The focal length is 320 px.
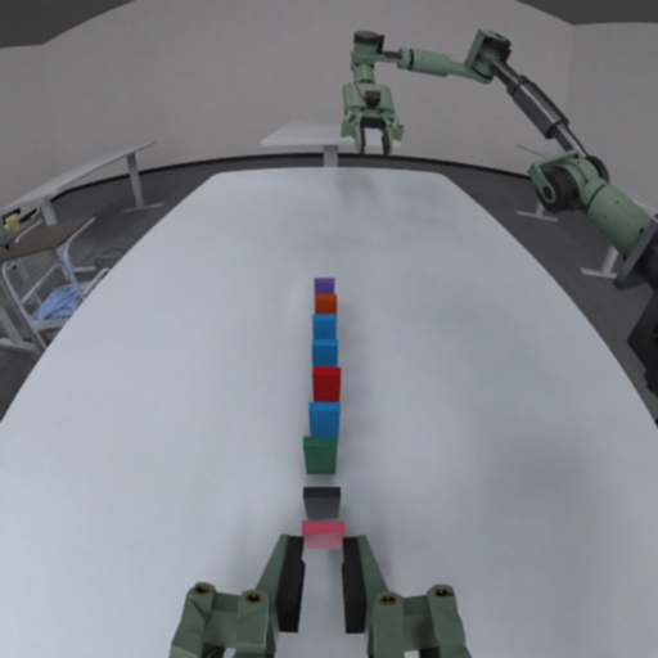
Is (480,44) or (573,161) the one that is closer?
(573,161)

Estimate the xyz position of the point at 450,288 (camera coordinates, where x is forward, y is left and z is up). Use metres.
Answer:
(0.393, -0.156, 0.052)

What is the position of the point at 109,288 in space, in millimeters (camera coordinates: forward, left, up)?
(396, 322, 59)

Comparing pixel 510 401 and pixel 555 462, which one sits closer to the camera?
pixel 555 462

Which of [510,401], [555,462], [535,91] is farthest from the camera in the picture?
[535,91]

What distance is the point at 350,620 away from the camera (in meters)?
0.09

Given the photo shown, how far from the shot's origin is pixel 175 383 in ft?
0.89

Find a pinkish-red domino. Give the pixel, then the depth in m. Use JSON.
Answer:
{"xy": [319, 531], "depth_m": 0.132}

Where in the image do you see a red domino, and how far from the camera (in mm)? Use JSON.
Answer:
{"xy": [320, 377], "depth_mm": 229}

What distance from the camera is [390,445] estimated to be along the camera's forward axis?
0.23m

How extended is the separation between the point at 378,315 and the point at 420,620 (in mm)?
296

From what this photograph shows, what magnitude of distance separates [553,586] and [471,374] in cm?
20.2

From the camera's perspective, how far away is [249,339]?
318mm

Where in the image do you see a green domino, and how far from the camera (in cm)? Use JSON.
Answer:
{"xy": [324, 462], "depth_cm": 19.7}

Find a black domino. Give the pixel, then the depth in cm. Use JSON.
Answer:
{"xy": [327, 503], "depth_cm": 16.3}

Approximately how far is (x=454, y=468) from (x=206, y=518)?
0.593 ft

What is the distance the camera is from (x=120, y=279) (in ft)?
1.36

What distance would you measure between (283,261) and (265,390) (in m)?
0.22

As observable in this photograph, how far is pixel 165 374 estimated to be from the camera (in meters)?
0.28

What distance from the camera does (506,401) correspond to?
10.12 inches

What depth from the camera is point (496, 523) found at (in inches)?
6.91
